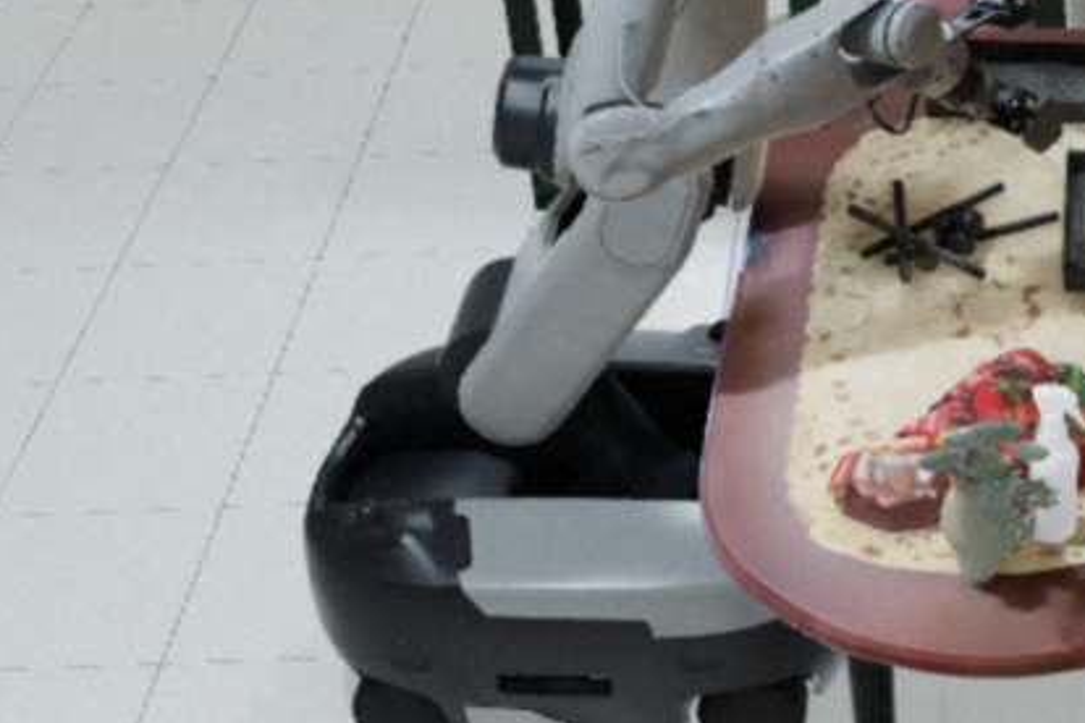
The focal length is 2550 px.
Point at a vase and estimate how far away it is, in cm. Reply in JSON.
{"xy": [978, 472], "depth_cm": 246.0}
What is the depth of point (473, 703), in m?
3.234
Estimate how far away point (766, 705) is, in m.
3.265
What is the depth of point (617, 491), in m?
3.313
